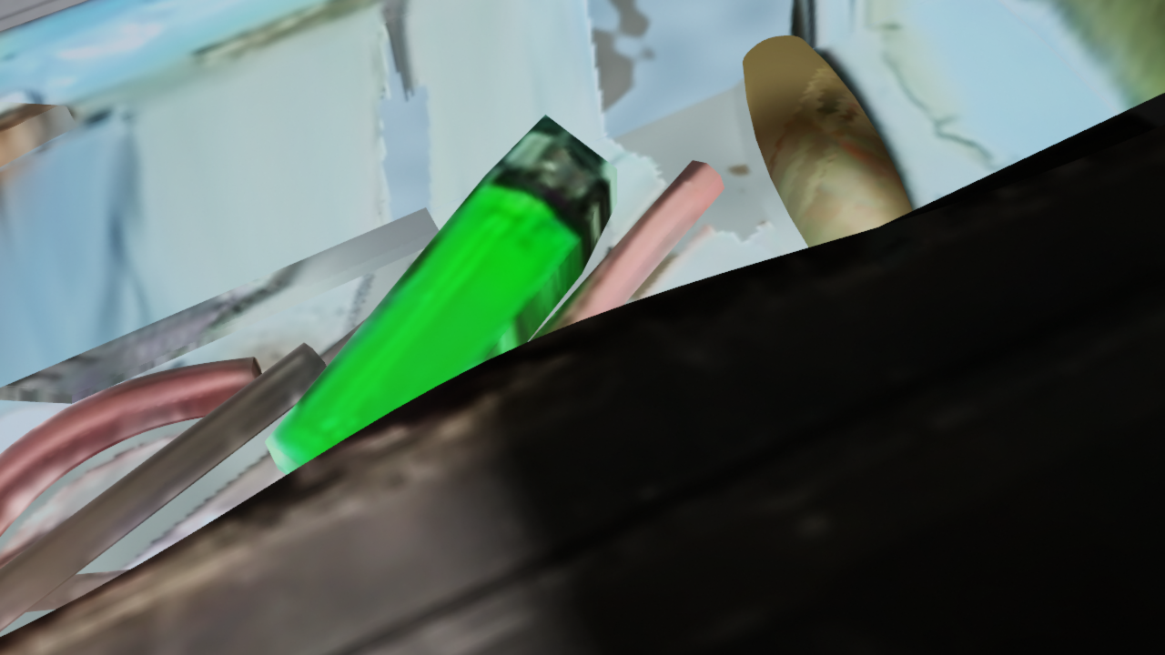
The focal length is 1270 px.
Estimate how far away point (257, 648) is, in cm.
10.9
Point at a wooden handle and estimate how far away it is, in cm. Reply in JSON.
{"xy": [839, 191], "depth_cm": 22.9}
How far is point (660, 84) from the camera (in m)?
0.26
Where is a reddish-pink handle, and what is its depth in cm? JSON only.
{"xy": [145, 401], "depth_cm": 21.7}
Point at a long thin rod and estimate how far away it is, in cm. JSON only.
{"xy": [153, 475], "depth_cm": 20.4}
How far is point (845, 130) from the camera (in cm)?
23.6
